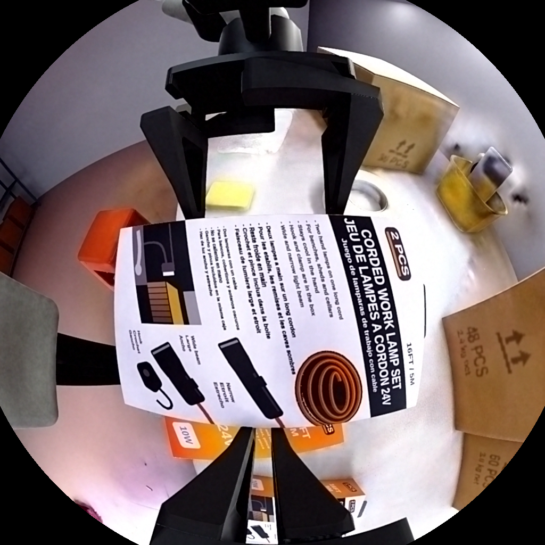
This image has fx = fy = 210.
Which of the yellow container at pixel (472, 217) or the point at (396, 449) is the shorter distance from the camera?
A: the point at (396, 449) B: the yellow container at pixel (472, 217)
A: the point at (396, 449)

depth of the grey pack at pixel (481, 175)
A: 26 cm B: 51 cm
A: 26 cm

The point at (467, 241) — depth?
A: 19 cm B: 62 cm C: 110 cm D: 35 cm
D: 35 cm

